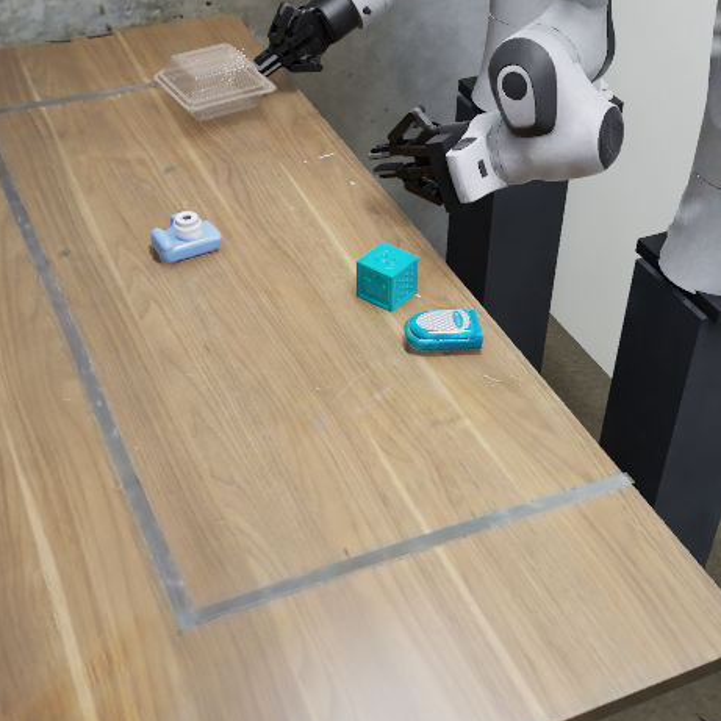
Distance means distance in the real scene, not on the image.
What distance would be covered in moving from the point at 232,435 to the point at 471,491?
260 mm

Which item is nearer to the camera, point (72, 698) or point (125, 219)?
point (72, 698)

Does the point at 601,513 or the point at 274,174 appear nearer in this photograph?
the point at 601,513

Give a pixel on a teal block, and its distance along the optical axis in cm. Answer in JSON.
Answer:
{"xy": [385, 266], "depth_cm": 133.0}

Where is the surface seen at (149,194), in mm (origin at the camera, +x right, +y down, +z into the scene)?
(-290, -228, 1549)

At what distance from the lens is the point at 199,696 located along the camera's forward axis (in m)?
0.939

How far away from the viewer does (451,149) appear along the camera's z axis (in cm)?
130.8

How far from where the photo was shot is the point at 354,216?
1.512m

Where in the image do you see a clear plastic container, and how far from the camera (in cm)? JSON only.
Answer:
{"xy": [204, 74], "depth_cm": 164.0}

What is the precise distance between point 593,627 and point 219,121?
103.2cm

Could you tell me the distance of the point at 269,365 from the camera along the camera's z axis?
1.271 meters

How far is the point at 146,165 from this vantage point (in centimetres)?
161.1

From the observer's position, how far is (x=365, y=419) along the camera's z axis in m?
1.202

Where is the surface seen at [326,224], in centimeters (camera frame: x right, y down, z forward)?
(-4.6, -18.2, 149.6)

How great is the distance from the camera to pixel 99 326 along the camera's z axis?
1.324 meters

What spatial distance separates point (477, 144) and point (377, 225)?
0.775 ft

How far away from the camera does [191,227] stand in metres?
1.411

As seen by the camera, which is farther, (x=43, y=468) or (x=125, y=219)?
(x=125, y=219)

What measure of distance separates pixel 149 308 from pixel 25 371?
6.60 inches
